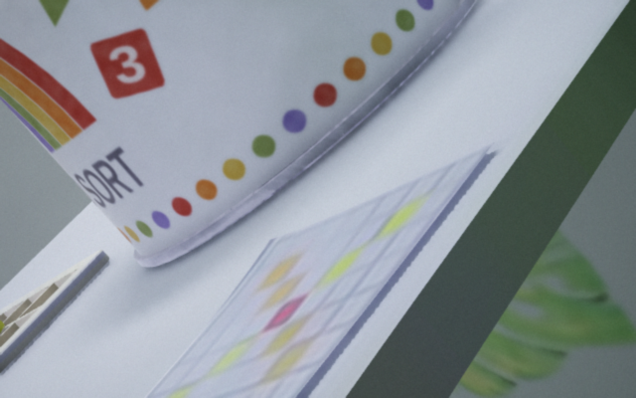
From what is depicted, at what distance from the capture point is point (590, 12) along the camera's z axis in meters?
0.362

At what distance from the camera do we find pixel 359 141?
0.438 metres

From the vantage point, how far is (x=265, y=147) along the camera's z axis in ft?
1.506

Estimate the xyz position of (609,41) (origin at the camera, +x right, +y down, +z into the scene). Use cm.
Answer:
(7.3, -3.9, 33.3)

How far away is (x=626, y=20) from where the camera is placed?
0.340m

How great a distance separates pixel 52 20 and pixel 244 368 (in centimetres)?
19.2

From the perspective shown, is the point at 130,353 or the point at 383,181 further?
the point at 130,353

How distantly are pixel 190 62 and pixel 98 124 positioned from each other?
0.044 m

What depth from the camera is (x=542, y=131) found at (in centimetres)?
30.6

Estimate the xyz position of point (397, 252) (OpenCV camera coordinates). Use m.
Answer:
(0.018, 0.012, 0.298)

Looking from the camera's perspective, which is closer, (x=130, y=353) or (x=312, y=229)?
(x=312, y=229)

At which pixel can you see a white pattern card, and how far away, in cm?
[318, 261], 34.0 cm

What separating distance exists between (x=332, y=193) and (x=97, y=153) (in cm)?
11.6

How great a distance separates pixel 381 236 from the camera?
318 mm

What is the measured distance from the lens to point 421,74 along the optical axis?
45.8 centimetres

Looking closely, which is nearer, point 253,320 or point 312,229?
point 253,320

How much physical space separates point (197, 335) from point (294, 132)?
0.352 ft

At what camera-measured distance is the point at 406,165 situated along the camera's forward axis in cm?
36.5

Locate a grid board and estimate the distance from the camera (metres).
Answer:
(17,315), 0.650 metres
